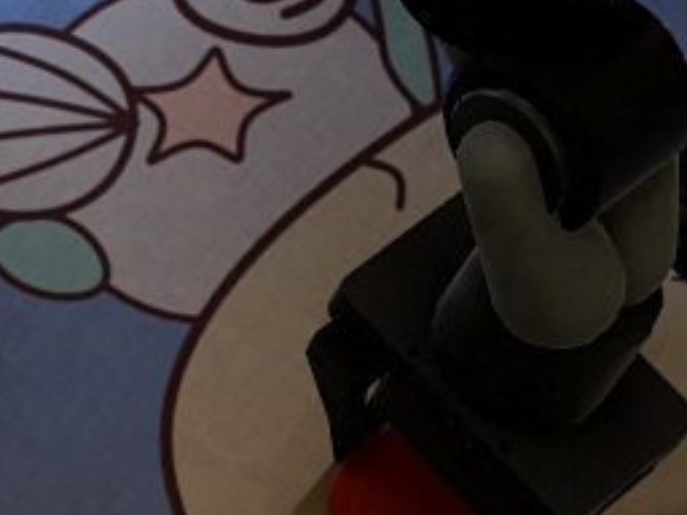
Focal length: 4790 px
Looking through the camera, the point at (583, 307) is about 1.38 m away.
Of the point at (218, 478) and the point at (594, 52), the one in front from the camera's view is the point at (594, 52).
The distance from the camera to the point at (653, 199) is 1.39 m.
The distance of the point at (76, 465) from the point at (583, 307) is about 0.27 m.
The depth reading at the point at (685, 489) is 1.58 m.
